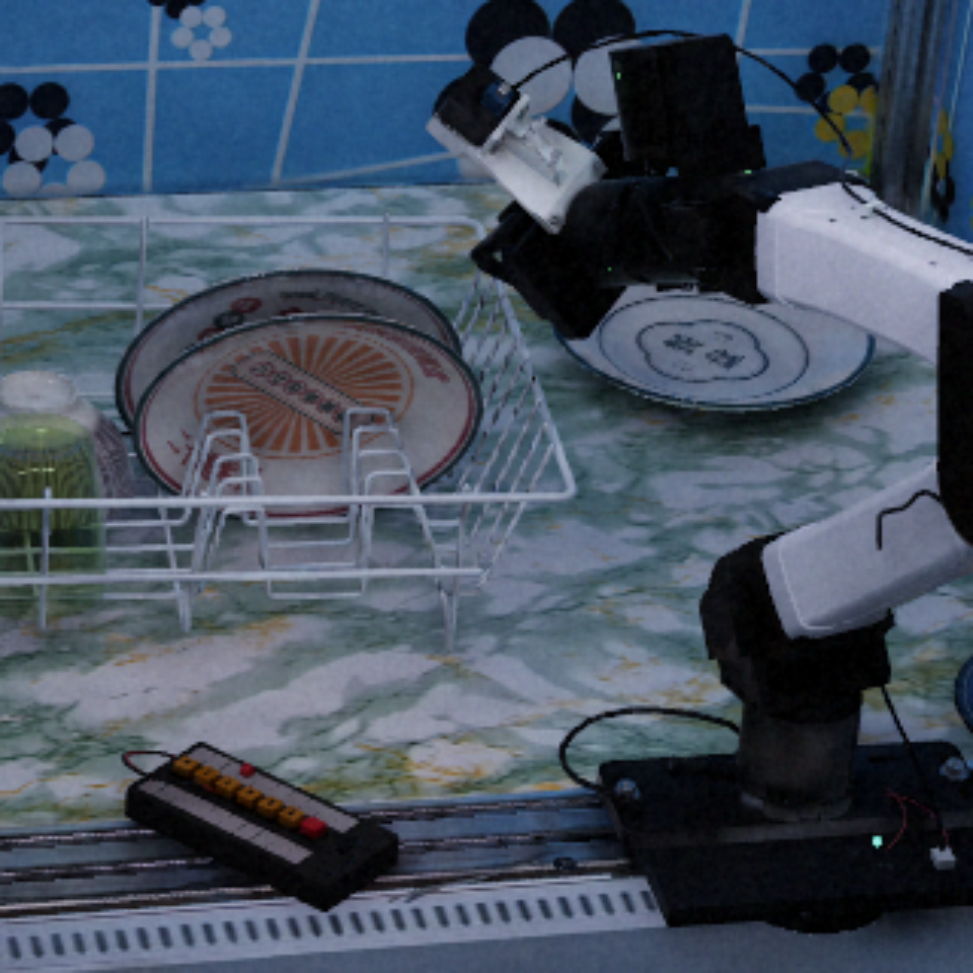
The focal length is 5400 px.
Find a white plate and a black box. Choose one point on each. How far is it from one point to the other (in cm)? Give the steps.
White plate: at (244, 363), depth ≈ 298.5 cm
Black box: at (186, 786), depth ≈ 279.4 cm
Gap in the image plane ≈ 22.4 cm
Depth gap = 298.5 − 279.4 = 19.1 cm
Distance = √(gap in the image plane² + depth gap²) = √(22.4² + 19.1²) = 29.4 cm
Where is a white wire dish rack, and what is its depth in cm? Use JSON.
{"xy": [466, 500], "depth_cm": 289.9}
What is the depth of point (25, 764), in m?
2.85
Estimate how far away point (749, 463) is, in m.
3.20
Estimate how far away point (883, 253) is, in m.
2.65
